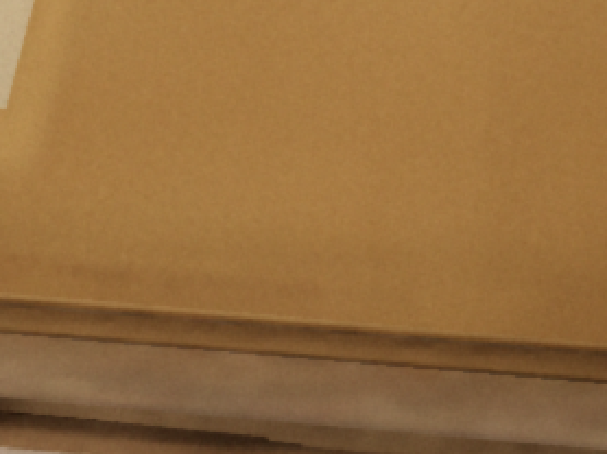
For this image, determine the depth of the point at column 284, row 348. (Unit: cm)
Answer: 10.1
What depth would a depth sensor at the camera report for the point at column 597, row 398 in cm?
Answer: 10.7
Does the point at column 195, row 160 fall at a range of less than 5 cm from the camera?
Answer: No
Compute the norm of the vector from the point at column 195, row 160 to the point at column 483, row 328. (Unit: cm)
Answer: 3.6
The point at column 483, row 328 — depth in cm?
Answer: 9.7
